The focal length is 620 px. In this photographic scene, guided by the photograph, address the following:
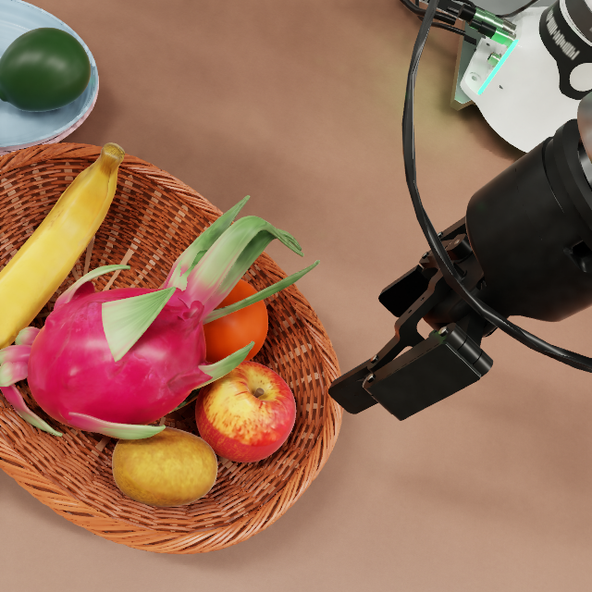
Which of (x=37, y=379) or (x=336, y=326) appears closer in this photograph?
(x=37, y=379)

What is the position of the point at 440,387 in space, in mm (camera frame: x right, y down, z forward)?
(65, 41, 280)

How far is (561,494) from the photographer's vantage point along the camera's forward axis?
1.891 ft

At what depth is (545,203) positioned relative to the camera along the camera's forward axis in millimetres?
255

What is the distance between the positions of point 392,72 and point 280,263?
0.344m

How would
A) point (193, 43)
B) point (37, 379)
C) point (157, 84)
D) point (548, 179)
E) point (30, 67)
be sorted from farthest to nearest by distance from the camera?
point (193, 43), point (157, 84), point (30, 67), point (37, 379), point (548, 179)

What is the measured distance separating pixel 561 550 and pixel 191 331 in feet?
1.266

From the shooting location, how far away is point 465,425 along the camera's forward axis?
58.0 centimetres

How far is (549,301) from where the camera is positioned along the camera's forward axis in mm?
273

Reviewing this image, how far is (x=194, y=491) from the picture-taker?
0.421 meters

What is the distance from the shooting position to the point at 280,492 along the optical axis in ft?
1.431

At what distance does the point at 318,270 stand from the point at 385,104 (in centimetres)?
27.0

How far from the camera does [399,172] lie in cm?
71.1

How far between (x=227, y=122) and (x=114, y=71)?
0.417 ft

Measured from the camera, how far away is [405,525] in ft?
1.696

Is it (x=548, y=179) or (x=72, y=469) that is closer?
(x=548, y=179)

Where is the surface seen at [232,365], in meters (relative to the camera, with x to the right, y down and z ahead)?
(-0.044, 0.048, 0.433)
